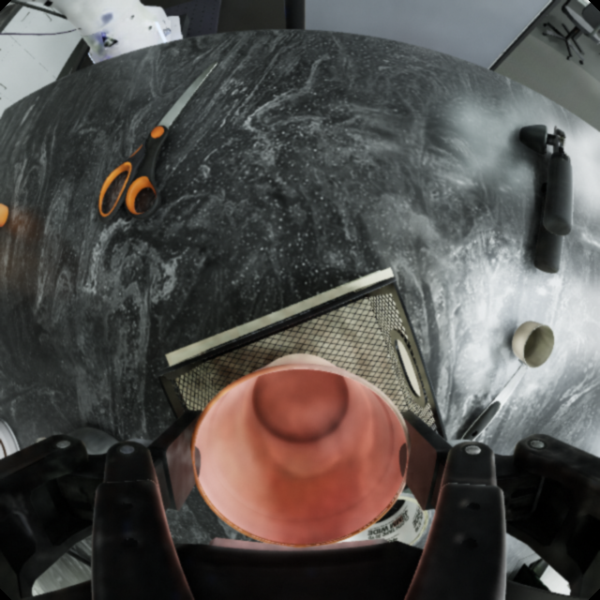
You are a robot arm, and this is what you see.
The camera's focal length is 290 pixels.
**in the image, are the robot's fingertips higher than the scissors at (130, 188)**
Nope.

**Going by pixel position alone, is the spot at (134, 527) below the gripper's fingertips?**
Yep.

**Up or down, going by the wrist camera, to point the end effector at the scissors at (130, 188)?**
In the gripper's camera frame, the direction toward the scissors is up.

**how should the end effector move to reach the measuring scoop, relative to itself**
To land the fingertips on the measuring scoop, translate the gripper 0.236 m to the right, 0.010 m up and 0.114 m forward.

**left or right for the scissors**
To center on the scissors, the arm must translate left.

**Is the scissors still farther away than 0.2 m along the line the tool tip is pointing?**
nope

